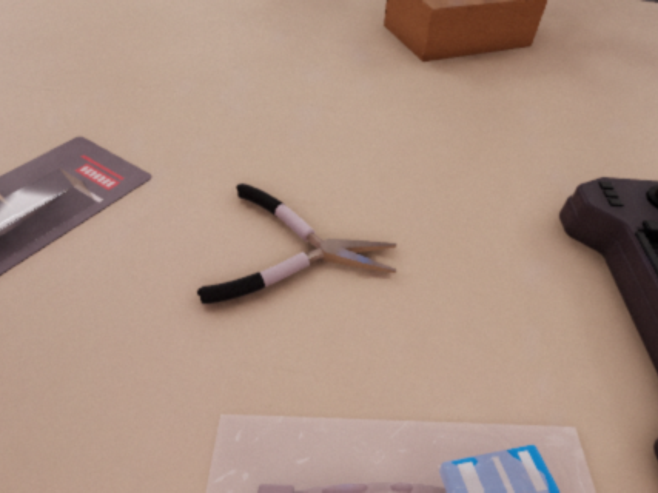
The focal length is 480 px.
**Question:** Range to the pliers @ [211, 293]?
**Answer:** About 28 centimetres.

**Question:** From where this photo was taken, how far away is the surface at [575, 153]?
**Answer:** About 42 centimetres.

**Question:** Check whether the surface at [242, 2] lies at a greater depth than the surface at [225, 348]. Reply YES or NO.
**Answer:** YES.

